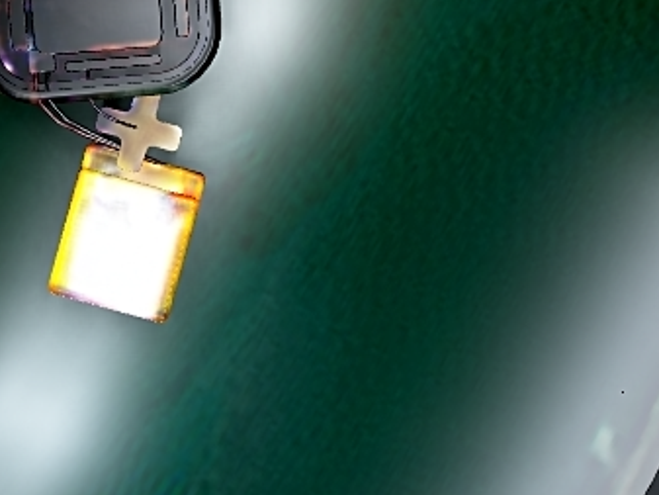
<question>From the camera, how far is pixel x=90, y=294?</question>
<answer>23.6cm</answer>
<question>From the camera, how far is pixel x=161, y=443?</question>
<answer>24.8cm</answer>
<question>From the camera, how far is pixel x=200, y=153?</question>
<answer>24.2cm</answer>
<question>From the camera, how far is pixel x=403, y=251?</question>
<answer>25.0cm</answer>
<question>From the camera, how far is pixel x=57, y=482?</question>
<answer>24.7cm</answer>
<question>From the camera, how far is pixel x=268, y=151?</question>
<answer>24.4cm</answer>
